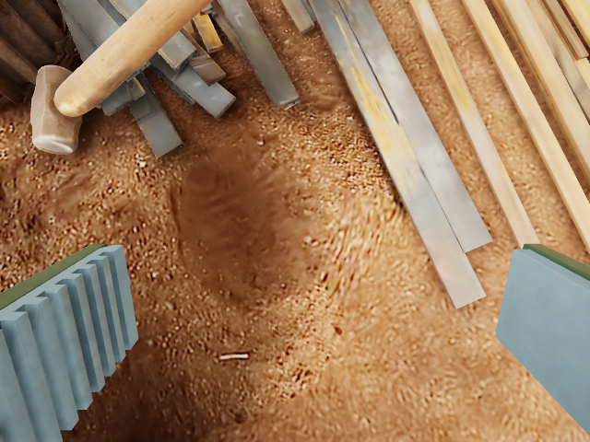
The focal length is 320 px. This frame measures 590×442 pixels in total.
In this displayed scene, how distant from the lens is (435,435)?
291mm

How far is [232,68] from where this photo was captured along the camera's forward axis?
1.249 ft

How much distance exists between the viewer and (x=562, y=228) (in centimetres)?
32.1

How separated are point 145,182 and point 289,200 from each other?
0.528 feet

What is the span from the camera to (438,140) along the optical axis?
0.338m

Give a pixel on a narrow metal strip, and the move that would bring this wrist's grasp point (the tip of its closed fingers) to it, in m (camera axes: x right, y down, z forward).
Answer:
[480,146], offset (0.190, -0.094, 0.260)

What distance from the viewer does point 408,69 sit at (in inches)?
14.31

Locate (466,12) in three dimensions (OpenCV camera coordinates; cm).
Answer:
(20.0, -24.3, 37.0)

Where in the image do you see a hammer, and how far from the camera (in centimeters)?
(114,66), 27.4 centimeters

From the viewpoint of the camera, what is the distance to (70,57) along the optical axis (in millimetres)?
386

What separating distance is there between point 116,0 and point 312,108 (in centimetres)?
25.9

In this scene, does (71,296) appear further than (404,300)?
No

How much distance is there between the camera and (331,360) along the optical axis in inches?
12.19

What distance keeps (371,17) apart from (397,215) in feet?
0.766

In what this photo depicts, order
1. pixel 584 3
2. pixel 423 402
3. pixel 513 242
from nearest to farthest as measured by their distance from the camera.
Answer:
pixel 423 402
pixel 513 242
pixel 584 3

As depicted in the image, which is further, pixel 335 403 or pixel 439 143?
pixel 439 143

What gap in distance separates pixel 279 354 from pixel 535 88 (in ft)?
1.289

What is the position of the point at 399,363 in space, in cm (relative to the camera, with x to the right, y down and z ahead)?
(10.0, 13.6, 30.5)

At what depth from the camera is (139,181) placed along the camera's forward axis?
35.1cm
